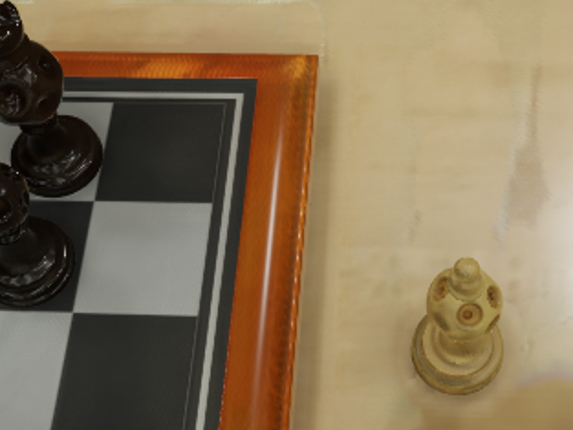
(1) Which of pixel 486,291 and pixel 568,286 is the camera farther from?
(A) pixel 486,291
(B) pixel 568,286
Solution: B
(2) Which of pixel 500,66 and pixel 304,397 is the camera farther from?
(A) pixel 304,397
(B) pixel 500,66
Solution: B
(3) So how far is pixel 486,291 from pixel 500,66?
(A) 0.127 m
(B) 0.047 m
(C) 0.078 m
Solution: A
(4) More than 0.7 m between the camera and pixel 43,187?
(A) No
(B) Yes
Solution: A
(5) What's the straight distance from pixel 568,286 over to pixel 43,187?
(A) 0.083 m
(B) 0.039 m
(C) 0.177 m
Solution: C
